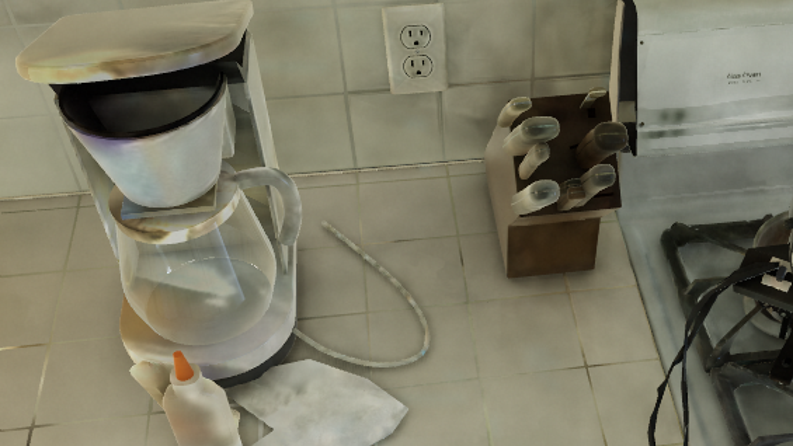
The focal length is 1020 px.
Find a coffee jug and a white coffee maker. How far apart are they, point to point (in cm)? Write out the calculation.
Coffee jug: pixel (229, 248), depth ≈ 95.0 cm
White coffee maker: pixel (110, 70), depth ≈ 77.2 cm
Offset across the image ≈ 12.3 cm
Depth offset = 95.0 - 77.2 = 17.8 cm
Distance = √(offset across the image² + depth offset²) = √(12.3² + 17.8²) = 21.6 cm
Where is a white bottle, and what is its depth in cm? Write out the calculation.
Location: (207, 428)
Opposite edges: (166, 415), (225, 395)
Apparent size = √((225 - 166)² + (415 - 395)²) = 62 px
Real size ≈ 5.6 cm
Distance from the camera = focal length × real size / apparent size = 1020 × 5.6 / 62 = 92.1 cm
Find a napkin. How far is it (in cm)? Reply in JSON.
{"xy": [317, 442], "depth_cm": 98.8}
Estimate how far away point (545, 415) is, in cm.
102.8
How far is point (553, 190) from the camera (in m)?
0.86
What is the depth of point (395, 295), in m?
1.13
